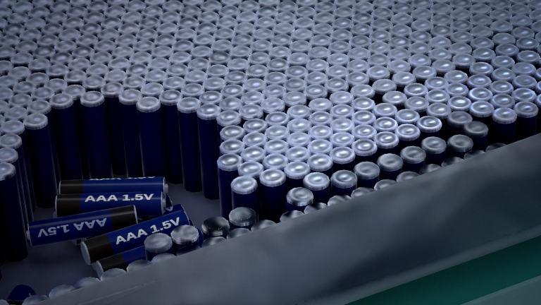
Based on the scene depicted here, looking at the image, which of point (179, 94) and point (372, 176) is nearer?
point (372, 176)

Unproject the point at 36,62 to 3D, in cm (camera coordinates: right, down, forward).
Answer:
(-10.1, -3.9, 66.5)

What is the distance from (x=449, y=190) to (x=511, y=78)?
78 millimetres

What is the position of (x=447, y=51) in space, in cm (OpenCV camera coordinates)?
(7.6, -4.4, 65.9)

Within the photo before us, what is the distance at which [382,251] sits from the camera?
0.578 m

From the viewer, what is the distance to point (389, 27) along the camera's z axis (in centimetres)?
67.8

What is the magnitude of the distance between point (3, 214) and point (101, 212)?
0.127 feet

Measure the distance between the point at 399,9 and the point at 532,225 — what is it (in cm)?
13.7

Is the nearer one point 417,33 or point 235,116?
point 235,116

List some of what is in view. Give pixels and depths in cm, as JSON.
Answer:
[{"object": "loose battery", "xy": [125, 219], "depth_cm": 61.1}]

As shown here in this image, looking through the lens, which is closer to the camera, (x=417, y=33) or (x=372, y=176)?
(x=372, y=176)

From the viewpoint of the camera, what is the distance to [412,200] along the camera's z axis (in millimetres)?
580

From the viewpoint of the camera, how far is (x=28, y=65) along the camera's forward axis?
66.3 centimetres

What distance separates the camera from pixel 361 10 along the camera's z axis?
692 millimetres

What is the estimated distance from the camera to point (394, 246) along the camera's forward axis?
579 mm

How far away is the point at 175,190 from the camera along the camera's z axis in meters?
0.657

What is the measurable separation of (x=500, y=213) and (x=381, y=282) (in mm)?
54

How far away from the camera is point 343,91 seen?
63.6cm
